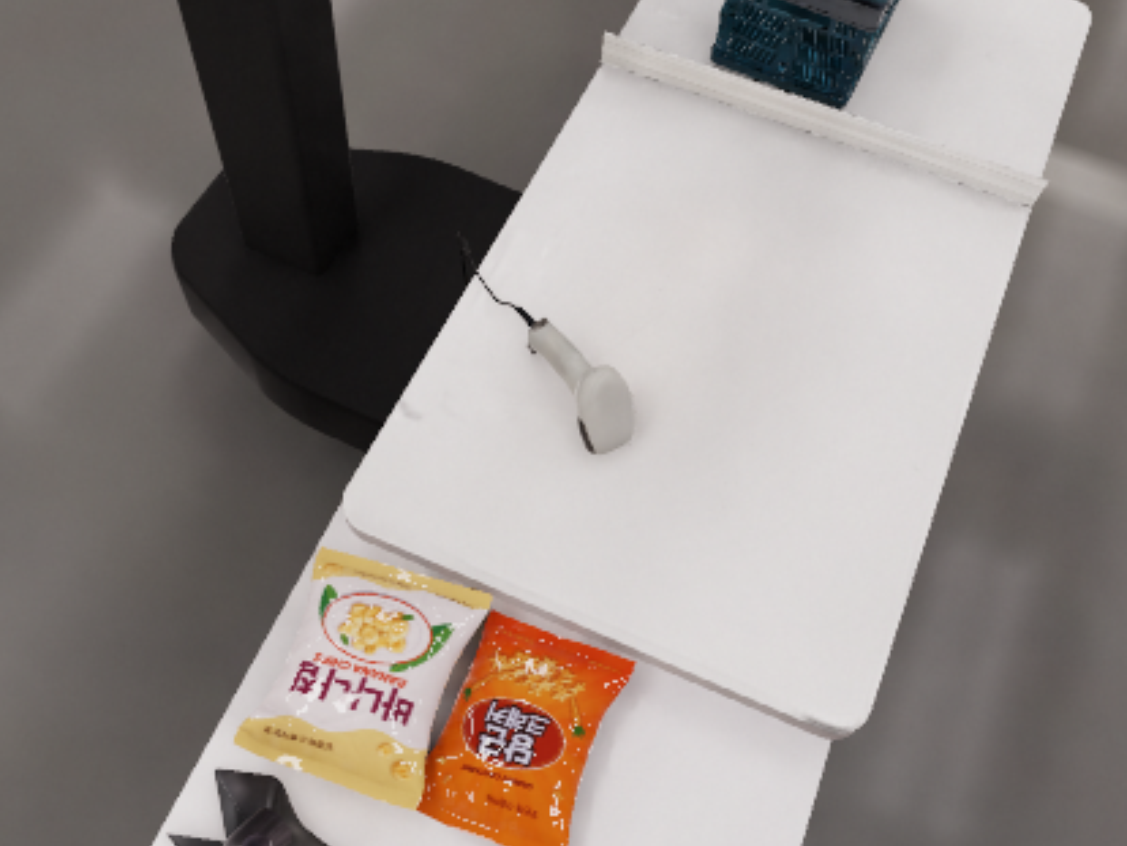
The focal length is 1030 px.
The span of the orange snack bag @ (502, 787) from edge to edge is 0.145 metres.
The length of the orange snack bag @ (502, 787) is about 0.216 metres.
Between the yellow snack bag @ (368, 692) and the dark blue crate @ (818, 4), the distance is 1.004 metres.
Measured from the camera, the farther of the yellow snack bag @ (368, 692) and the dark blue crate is the dark blue crate.
